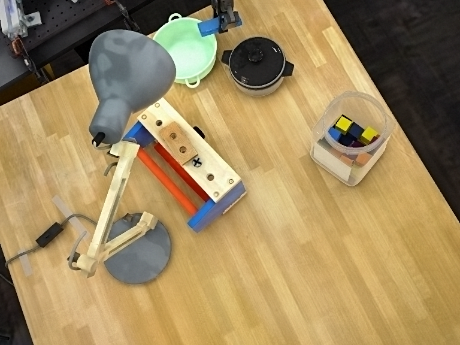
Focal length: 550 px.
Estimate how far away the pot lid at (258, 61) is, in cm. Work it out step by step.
Real span ≈ 11.8 cm
Endpoints: (230, 61), (283, 61)
Span in the image = 283 − 230 = 53 px
Depth = focal length × real span ÷ span in the image = 550 × 11.8 ÷ 53 = 122.5 cm
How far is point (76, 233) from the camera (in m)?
1.225
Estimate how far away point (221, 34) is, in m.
1.316
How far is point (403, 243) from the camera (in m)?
1.131
